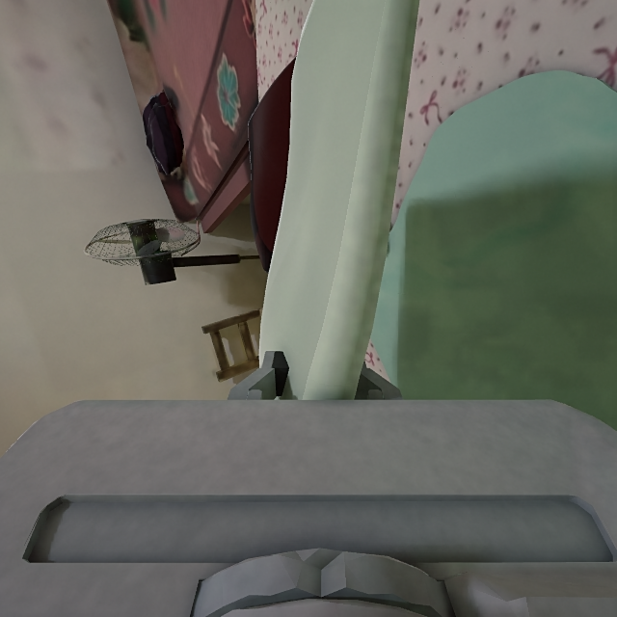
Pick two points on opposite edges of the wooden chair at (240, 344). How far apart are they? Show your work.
True size: about 31.2 cm
Edges: (232, 317), (248, 371)
Size in pixels = sqrt((248 - 232)^2 + (371 - 317)^2) = 56 px
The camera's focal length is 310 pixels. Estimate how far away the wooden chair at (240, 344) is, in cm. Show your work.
Depth = focal length * true size / size in pixels = 310 * 31.2 / 56 = 172.7 cm
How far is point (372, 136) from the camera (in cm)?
9.3
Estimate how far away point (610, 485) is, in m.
0.085
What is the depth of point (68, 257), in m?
1.387
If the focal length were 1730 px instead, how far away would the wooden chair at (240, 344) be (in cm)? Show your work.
Depth = focal length * true size / size in pixels = 1730 * 31.2 / 56 = 963.9 cm
